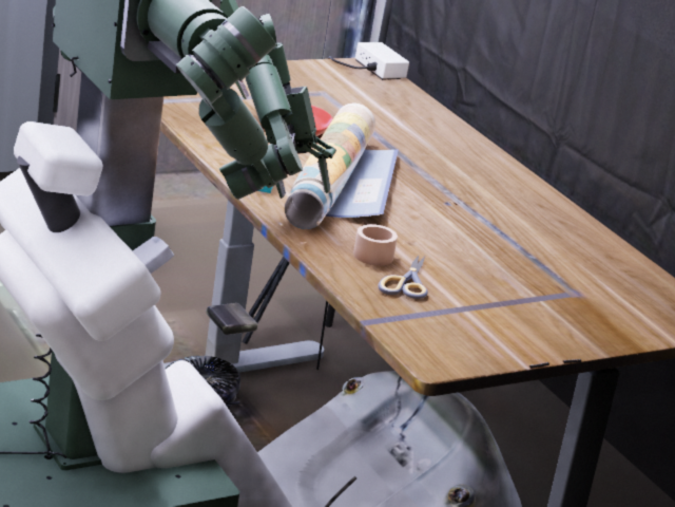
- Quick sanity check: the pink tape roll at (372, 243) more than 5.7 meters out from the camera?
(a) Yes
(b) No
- (b)
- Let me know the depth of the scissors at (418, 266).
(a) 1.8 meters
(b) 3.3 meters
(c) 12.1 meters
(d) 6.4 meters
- (b)
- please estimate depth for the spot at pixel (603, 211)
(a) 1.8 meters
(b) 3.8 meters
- (b)
